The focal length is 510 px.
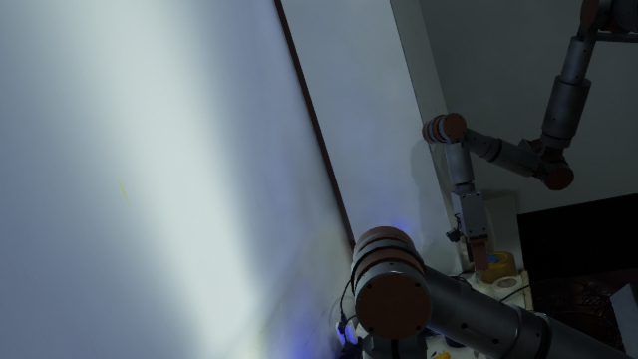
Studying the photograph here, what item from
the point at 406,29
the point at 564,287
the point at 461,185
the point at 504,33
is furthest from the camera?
the point at 504,33

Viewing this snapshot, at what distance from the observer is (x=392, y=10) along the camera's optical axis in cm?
118.0

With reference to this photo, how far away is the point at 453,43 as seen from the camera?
1993 mm

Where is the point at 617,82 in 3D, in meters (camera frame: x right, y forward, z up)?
(1.083, 1.862, 0.353)

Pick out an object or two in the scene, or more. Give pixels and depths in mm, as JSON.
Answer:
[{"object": "dark fan grille", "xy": [614, 328], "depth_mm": 1297}]

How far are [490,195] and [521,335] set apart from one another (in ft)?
5.91

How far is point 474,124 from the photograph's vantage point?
6.737 ft

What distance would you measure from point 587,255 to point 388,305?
59.41 inches

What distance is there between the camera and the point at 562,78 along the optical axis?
3.630 ft

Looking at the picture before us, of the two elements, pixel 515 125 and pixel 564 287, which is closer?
pixel 564 287

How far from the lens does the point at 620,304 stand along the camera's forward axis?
526mm

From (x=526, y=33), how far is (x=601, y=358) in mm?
1737

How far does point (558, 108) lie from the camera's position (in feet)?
3.68

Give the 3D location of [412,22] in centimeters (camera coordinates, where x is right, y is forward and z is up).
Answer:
(26.1, 143.5, 43.9)

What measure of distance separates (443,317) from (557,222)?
140.5cm

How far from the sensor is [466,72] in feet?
6.59

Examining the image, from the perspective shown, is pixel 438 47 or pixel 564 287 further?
pixel 438 47

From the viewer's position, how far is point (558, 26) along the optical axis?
186.9 cm
